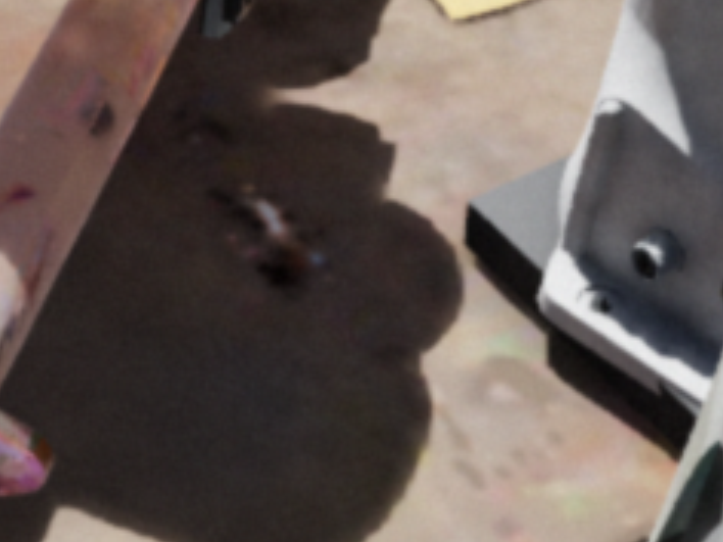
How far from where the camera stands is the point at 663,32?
0.919 meters

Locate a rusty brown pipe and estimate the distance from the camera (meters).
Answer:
[114, 53], 0.981 meters

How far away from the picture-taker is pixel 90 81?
0.967 meters

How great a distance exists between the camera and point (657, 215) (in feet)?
3.103

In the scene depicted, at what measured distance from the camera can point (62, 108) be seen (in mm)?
954

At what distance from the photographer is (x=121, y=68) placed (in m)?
0.979

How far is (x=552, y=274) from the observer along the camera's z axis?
97.9 centimetres
